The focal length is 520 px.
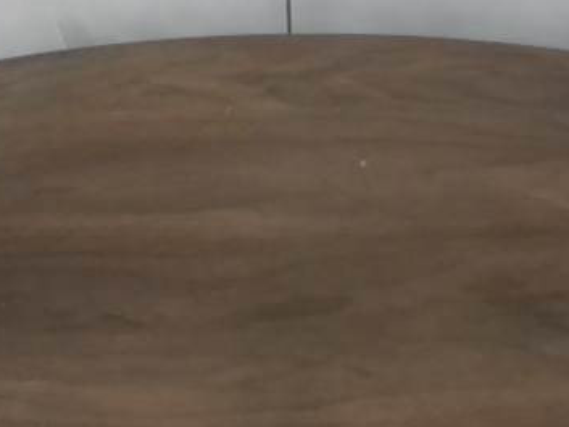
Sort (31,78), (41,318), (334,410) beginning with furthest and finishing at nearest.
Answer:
(31,78) > (41,318) > (334,410)

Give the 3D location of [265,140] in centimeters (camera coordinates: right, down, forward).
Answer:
(-1.5, -5.5, 39.2)

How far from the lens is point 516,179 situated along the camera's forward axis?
36.4 centimetres

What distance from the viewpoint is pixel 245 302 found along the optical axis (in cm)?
32.4

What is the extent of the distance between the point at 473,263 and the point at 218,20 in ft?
1.225

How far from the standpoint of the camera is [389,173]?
37.1cm

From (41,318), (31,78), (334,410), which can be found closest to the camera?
(334,410)

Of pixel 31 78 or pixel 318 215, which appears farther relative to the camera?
pixel 31 78

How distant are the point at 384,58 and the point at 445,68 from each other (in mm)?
54

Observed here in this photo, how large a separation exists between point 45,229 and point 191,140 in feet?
0.424

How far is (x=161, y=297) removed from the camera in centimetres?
32.8

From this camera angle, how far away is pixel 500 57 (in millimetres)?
437

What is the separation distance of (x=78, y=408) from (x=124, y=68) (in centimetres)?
29.7

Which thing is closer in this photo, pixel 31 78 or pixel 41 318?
pixel 41 318

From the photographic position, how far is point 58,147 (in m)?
0.403

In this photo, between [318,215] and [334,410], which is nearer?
[334,410]

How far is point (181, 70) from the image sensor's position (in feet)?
1.446

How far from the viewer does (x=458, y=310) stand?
0.313 meters

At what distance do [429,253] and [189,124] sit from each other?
0.209 metres

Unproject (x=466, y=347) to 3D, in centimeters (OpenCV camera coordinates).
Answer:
(11.2, 8.2, 30.0)

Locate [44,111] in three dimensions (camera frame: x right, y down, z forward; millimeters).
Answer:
(-214, -92, 427)

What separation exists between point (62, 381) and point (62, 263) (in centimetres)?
8.5

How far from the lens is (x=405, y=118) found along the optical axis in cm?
39.9
